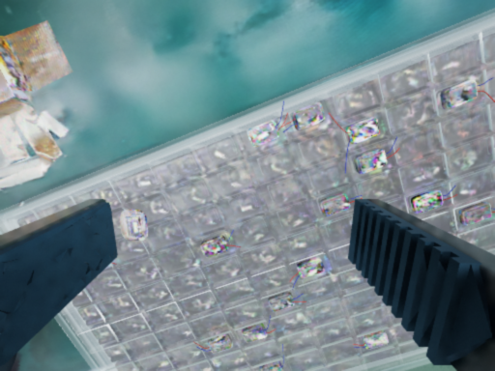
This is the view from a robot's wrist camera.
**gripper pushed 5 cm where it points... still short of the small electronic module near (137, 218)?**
Yes.

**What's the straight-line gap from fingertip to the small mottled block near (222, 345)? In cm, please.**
About 19 cm.

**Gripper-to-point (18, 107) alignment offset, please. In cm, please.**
Left: 18 cm; up: 6 cm.

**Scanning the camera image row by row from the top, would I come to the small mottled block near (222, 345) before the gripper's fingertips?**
No.

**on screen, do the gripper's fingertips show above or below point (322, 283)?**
Above.

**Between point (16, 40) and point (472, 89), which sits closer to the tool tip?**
Point (472, 89).

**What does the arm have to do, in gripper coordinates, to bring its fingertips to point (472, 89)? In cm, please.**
Right: 17 cm; up: 7 cm; forward: 9 cm.

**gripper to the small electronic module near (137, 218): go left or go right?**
Left.

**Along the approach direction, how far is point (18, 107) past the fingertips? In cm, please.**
About 11 cm.

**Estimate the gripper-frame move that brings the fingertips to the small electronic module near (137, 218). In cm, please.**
Left: 9 cm; down: 3 cm; forward: 9 cm.

